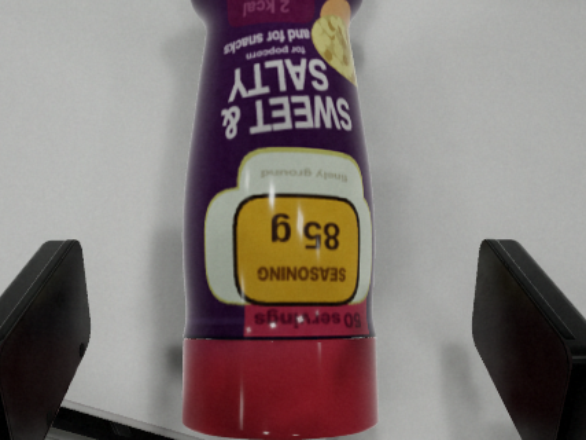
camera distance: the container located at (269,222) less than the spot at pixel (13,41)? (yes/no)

Yes.

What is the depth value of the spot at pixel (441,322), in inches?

7.3

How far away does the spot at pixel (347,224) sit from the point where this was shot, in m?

0.144

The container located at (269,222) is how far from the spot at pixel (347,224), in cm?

1.9

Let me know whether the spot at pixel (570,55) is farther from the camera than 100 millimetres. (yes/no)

Yes.

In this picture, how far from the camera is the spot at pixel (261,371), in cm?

13.3

